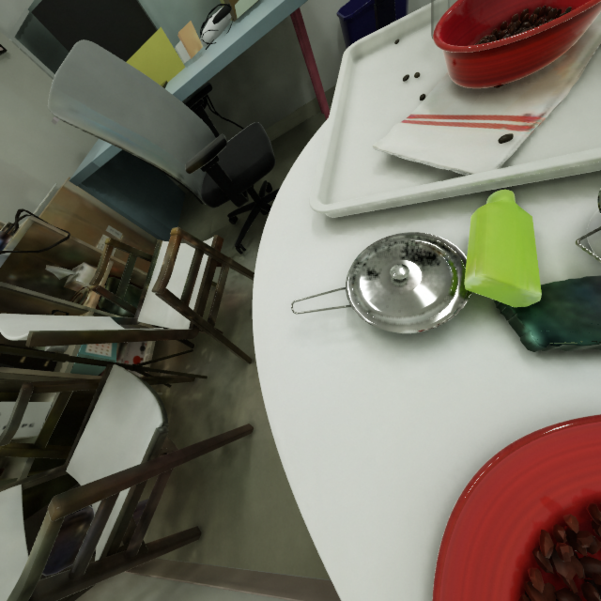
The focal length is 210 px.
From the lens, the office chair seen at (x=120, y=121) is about 94.4 centimetres away.
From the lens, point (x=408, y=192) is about 22.0 centimetres away.
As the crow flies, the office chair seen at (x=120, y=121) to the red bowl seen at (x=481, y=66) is 134.2 centimetres.
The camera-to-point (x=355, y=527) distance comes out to 15.6 centimetres.
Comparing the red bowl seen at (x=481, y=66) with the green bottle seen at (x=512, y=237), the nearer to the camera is the green bottle.
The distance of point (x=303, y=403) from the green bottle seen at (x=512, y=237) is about 22.3 centimetres.
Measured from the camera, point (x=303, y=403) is 20.8 centimetres away.
